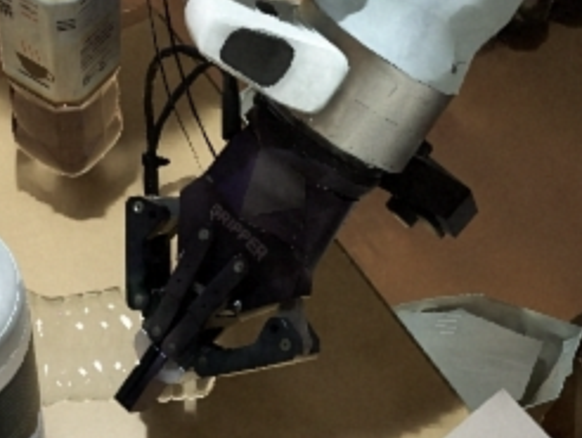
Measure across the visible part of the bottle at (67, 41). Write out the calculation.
Physical size ≈ 6.8 cm
Endpoints: (0, 43), (120, 41)
Size in the image = sqrt((120 - 0)^2 + (43 - 41)^2) = 120 px
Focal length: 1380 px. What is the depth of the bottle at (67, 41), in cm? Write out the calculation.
Depth = focal length * physical size / size in the image = 1380 * 6.8 / 120 = 78.2 cm
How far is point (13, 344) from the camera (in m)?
0.560
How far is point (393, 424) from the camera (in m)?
0.777
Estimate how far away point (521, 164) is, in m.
1.883
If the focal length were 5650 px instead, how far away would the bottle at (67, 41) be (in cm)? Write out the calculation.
Depth = focal length * physical size / size in the image = 5650 * 6.8 / 120 = 320.2 cm
